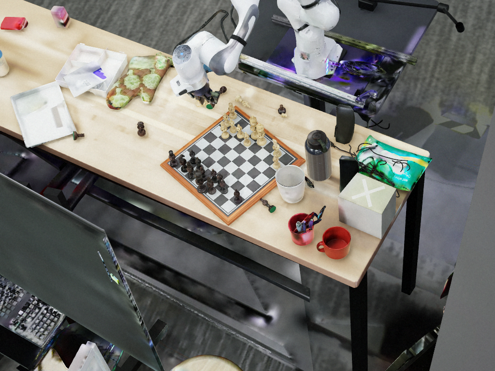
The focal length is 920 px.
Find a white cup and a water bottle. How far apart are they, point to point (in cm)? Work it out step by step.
White cup: pixel (290, 193), depth ~ 316.2 cm
Water bottle: pixel (322, 168), depth ~ 320.2 cm
Offset across the image ~ 14.1 cm
Depth offset = 320.2 - 316.2 = 4.0 cm
Straight-line distance = sqrt(offset across the image**2 + depth offset**2) = sqrt(14.1**2 + 4.0**2) = 14.7 cm
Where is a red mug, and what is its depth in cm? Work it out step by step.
Position in the image: (338, 240)
Edges: (328, 256), (344, 228)
Apparent span = sqrt((344 - 328)**2 + (256 - 228)**2) = 32 px
Real span ~ 10.9 cm
Distance from the camera = focal length * real span / apparent span = 920 * 10.9 / 32 = 313.4 cm
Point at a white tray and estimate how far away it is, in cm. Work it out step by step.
Position in the image: (38, 120)
Edges: (18, 122), (66, 106)
Apparent span = sqrt((66 - 18)**2 + (122 - 106)**2) = 51 px
Real span ~ 19.5 cm
Distance from the camera = focal length * real span / apparent span = 920 * 19.5 / 51 = 351.8 cm
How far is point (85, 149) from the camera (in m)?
3.48
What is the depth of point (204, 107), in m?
3.53
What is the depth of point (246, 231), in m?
3.19
